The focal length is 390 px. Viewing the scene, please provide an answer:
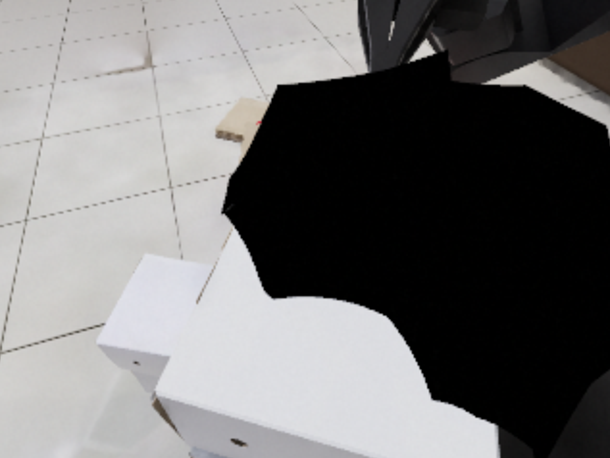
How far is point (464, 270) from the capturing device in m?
0.02

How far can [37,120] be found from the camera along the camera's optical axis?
1382mm

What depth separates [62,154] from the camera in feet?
4.11

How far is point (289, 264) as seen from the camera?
0.02 m

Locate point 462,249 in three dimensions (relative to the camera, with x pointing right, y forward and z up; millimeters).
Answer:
(7, 19, -1)

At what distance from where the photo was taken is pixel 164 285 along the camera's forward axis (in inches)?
17.49

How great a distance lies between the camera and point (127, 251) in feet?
3.28

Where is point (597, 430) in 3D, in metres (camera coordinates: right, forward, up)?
(0.365, 0.519, -0.249)

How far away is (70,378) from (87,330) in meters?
0.10

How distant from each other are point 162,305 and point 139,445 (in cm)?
44.6

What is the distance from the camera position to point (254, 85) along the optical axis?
1529 millimetres

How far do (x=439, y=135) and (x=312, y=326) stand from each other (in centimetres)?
17.7

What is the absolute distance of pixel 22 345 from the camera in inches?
32.89

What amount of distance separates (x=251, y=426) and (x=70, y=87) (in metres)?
1.79

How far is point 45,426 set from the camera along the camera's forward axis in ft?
2.41

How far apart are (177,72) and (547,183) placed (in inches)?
71.34

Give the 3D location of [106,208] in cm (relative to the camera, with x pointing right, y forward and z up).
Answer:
(-57.2, 109.5, 6.4)
